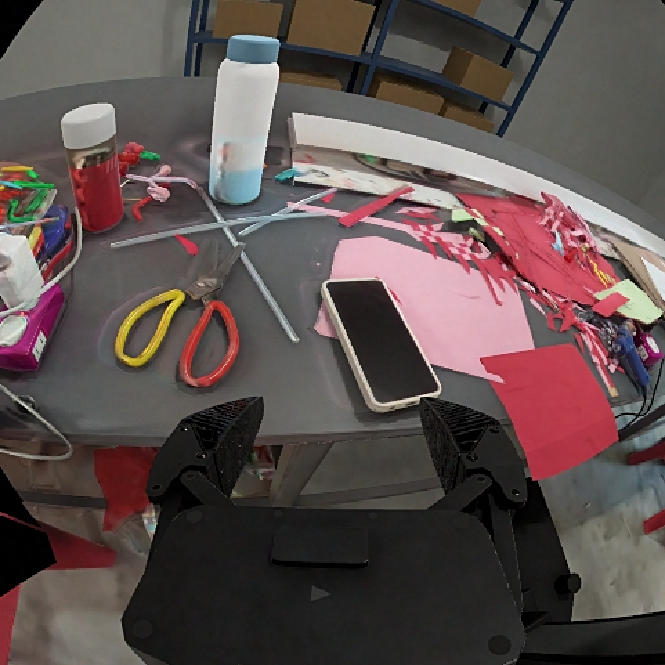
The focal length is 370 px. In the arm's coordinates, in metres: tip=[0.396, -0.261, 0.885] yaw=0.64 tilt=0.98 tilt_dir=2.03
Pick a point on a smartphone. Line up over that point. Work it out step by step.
Smartphone: at (393, 376)
Where the gripper would land: (267, 538)
Error right in the image ≈ 0.072 m
Error up in the image ≈ 0.080 m
Image right, in the arm's axes = (cos(yaw), sin(yaw)) = (cos(0.64), sin(0.64)) = (0.802, 0.597)
Image up, in the arm's axes = (-sin(yaw), cos(yaw)) = (-0.597, 0.802)
Move = error right * image right + error up * image up = 0.072 * (0.802, 0.597) + 0.080 * (-0.597, 0.802) = (0.010, 0.107) m
Target = tip + move = (0.396, -0.261) + (0.010, 0.107) = (0.406, -0.154) m
Length of the move = sqrt(0.010^2 + 0.107^2) = 0.107 m
Lined up to begin with (within 0.02 m)? 0.107 >= 0.02, so no
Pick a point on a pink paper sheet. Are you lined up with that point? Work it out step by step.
Pink paper sheet: at (433, 304)
Where the gripper would land: (267, 538)
Error right in the image ≈ 0.144 m
Error up in the image ≈ 0.212 m
Image right, in the arm's axes = (cos(yaw), sin(yaw)) = (cos(0.64), sin(0.64)) = (0.802, 0.597)
Image up, in the arm's axes = (-sin(yaw), cos(yaw)) = (-0.597, 0.802)
Move = error right * image right + error up * image up = 0.144 * (0.802, 0.597) + 0.212 * (-0.597, 0.802) = (-0.011, 0.256) m
Target = tip + move = (0.396, -0.261) + (-0.011, 0.256) = (0.385, -0.005) m
Length of the move = sqrt((-0.011)^2 + 0.256^2) = 0.256 m
Lined up (within 0.02 m)? 0.256 >= 0.02, so no
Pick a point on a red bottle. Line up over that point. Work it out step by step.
Red bottle: at (89, 197)
Where the gripper would land: (267, 538)
Error right in the image ≈ -0.312 m
Error up in the image ≈ 0.244 m
Image right, in the arm's axes = (cos(yaw), sin(yaw)) = (cos(0.64), sin(0.64)) = (0.802, 0.597)
Image up, in the arm's axes = (-sin(yaw), cos(yaw)) = (-0.597, 0.802)
Move = error right * image right + error up * image up = -0.312 * (0.802, 0.597) + 0.244 * (-0.597, 0.802) = (-0.396, 0.009) m
Target = tip + move = (0.396, -0.261) + (-0.396, 0.009) = (0.000, -0.252) m
Length of the move = sqrt((-0.396)^2 + 0.009^2) = 0.396 m
Lined up to begin with (within 0.02 m)? 0.396 >= 0.02, so no
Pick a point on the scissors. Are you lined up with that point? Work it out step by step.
Scissors: at (216, 274)
Where the gripper would land: (267, 538)
Error right in the image ≈ -0.121 m
Error up in the image ≈ 0.184 m
Image right, in the arm's axes = (cos(yaw), sin(yaw)) = (cos(0.64), sin(0.64)) = (0.802, 0.597)
Image up, in the arm's axes = (-sin(yaw), cos(yaw)) = (-0.597, 0.802)
Move = error right * image right + error up * image up = -0.121 * (0.802, 0.597) + 0.184 * (-0.597, 0.802) = (-0.207, 0.075) m
Target = tip + move = (0.396, -0.261) + (-0.207, 0.075) = (0.189, -0.186) m
Length of the move = sqrt((-0.207)^2 + 0.075^2) = 0.220 m
Lined up (within 0.02 m)? 0.220 >= 0.02, so no
